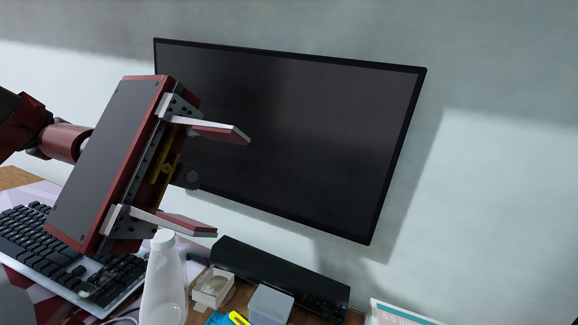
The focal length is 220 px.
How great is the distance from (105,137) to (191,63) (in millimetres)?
268

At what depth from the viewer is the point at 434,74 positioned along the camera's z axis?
33.5 centimetres

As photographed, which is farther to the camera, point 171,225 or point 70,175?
point 70,175

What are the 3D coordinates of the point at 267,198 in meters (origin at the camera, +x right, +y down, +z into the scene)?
(-0.043, 0.073, 0.439)

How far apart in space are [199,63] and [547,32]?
517mm

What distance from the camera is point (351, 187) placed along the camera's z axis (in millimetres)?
374

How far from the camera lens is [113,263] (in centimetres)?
43.7

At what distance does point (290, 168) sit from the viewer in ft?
1.32

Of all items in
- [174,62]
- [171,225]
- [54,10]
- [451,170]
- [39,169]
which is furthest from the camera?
[39,169]

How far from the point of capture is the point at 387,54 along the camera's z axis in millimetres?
348

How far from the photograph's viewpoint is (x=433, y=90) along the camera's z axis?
340 mm

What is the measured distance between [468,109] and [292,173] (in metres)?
0.29

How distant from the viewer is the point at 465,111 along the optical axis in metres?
0.33

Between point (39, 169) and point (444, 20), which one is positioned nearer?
point (444, 20)

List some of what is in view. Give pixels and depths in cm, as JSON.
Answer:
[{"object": "open rectangular box", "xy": [216, 291], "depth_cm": 41.8}, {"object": "black sound bar", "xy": [291, 282], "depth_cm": 42.7}, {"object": "translucent bottle", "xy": [165, 266], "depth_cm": 31.6}]

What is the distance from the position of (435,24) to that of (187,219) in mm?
408

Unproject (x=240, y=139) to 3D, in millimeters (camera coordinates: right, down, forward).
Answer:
(-38, -18, 173)

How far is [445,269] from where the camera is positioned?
40.7 cm
